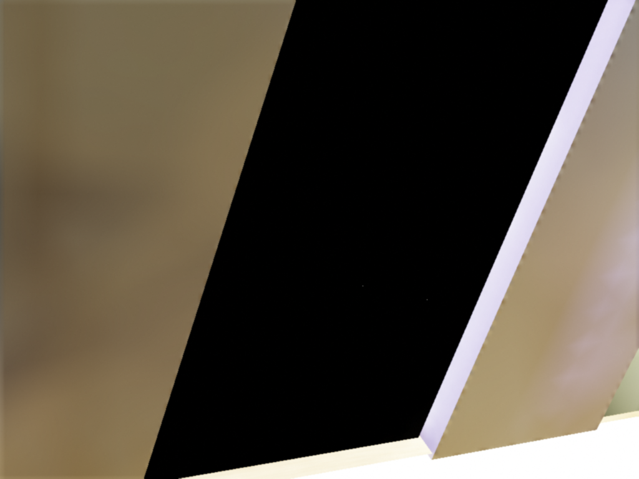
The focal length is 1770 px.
point-to-point distance the spot at 210,78–the spot at 342,229 (centimeters): 77
sensor-to-spot at 210,78 distance (centimeters): 376
nearer to lens (the spot at 616,256 / the spot at 62,335): spot at 62,335
distance from camera to the spot at 460,416 (centimeters): 505
